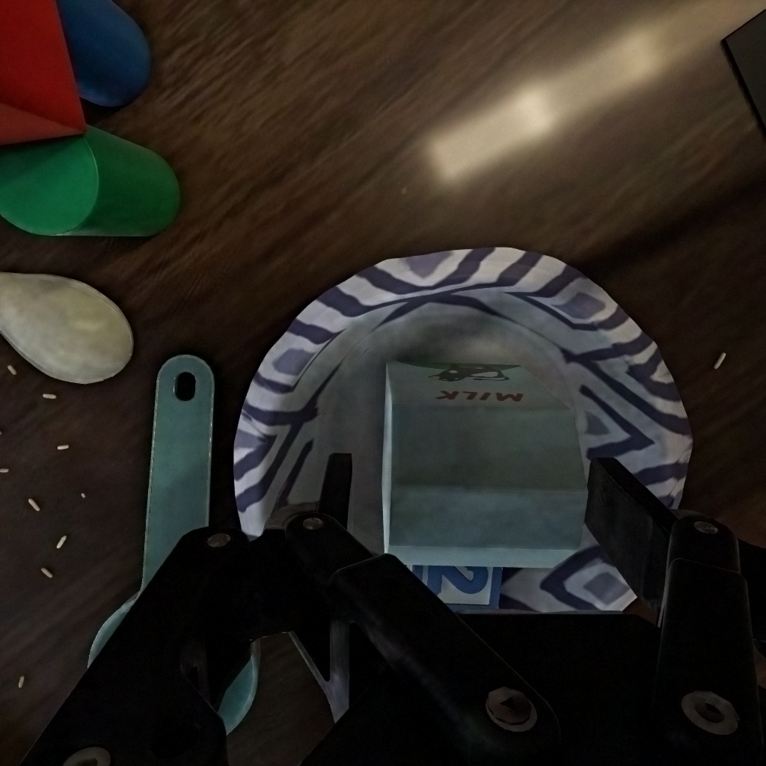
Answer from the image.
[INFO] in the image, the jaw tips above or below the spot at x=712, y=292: below
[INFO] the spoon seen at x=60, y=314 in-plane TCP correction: 13.4 cm to the left, 4.6 cm up
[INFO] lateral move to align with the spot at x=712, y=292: 9.5 cm to the right
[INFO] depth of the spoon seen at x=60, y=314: 18.8 cm
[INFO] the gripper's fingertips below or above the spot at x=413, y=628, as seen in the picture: above
